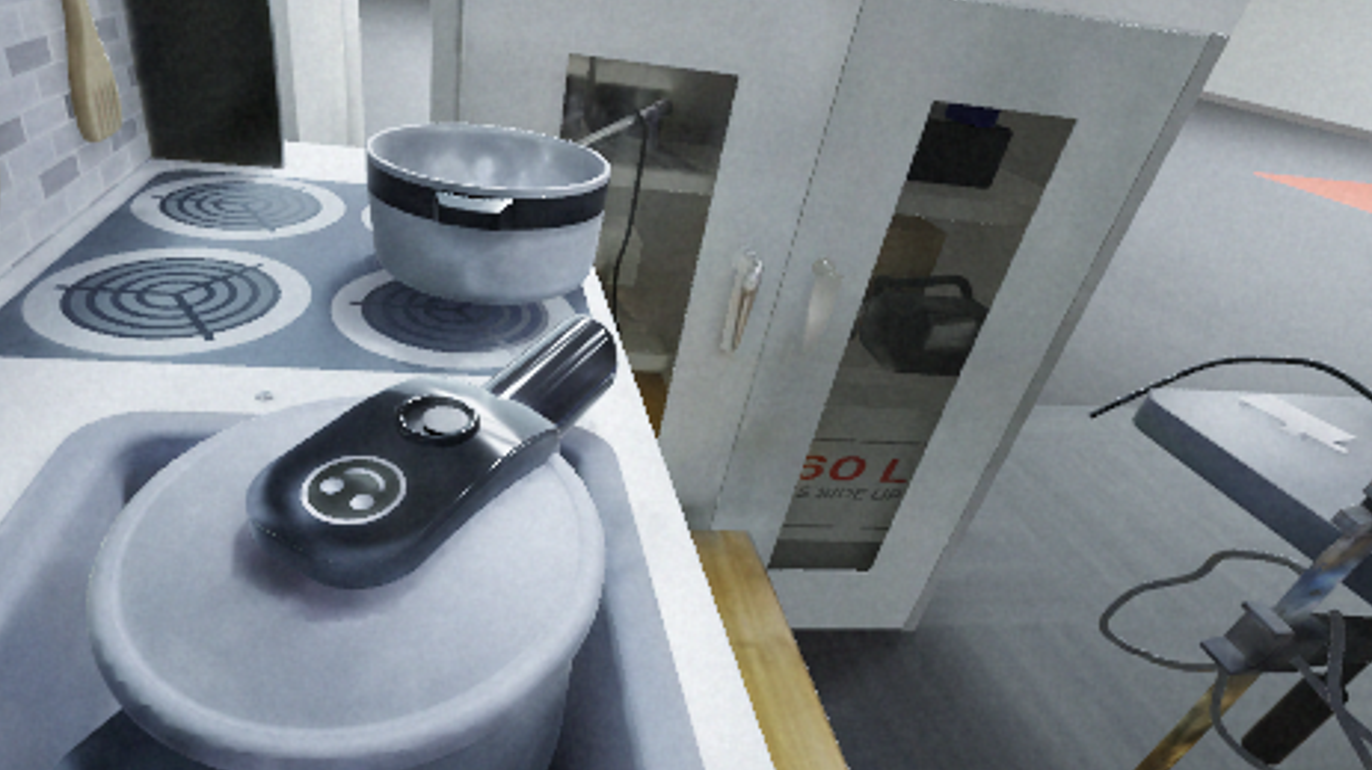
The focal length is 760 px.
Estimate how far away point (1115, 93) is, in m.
0.909
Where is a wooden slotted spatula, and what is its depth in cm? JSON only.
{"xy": [87, 48], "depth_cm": 40.1}
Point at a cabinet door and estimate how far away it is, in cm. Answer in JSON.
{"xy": [878, 297], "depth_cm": 103.1}
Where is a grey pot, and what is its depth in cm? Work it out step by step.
Position in the image: (511, 217)
Edge pixels: (371, 214), (603, 214)
Apparent span = 603 − 371 = 232 px
Physical span ≈ 11.4 cm
Distance from the camera = focal length × physical span ÷ apparent span = 760 × 11.4 ÷ 232 = 37.3 cm
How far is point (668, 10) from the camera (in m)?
0.805
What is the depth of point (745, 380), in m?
1.077
